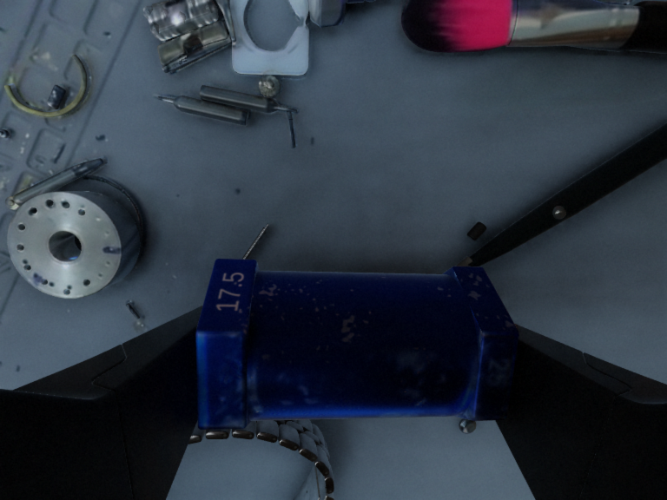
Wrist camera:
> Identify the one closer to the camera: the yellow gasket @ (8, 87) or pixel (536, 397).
pixel (536, 397)
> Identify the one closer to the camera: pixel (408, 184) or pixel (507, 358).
pixel (507, 358)
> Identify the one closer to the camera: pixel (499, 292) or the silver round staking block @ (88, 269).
silver round staking block @ (88, 269)
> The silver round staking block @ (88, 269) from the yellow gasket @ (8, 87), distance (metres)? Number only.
0.060
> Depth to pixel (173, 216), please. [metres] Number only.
0.122
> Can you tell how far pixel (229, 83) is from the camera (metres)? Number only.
0.116
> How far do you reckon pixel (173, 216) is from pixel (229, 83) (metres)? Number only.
0.047
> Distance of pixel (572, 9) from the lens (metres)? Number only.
0.109
